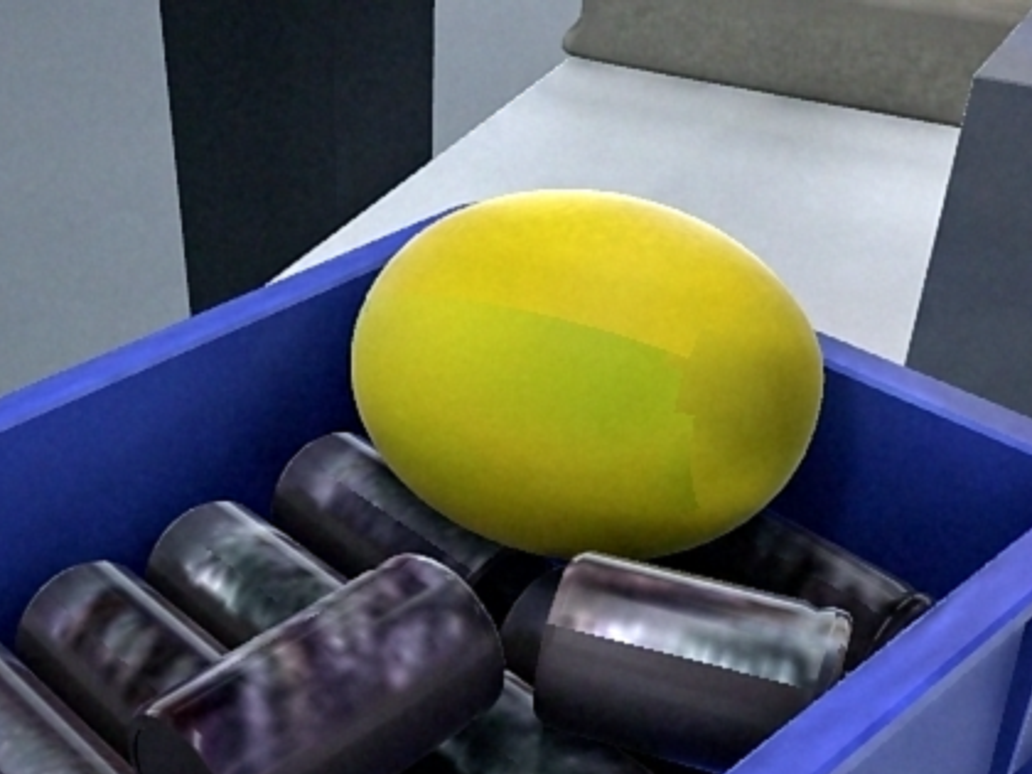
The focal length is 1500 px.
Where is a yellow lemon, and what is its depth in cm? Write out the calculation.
Location: (588, 418)
Opposite edges: (351, 374), (822, 374)
Span in pixels = 822 - 351 = 471 px
Actual span: about 7.7 cm
Distance = focal length * actual span / span in pixels = 1500 * 7.7 / 471 = 24.5 cm
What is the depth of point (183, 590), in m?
0.269
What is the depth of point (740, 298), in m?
0.228
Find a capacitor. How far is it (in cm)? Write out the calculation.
Location: (745, 657)
Opposite edges: (671, 761), (713, 580)
Span in pixels = sqrt((713 - 671)^2 + (761 - 580)^2) = 186 px
Actual span: about 2.7 cm
Distance = focal length * actual span / span in pixels = 1500 * 2.7 / 186 = 21.8 cm
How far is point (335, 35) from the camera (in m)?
0.978
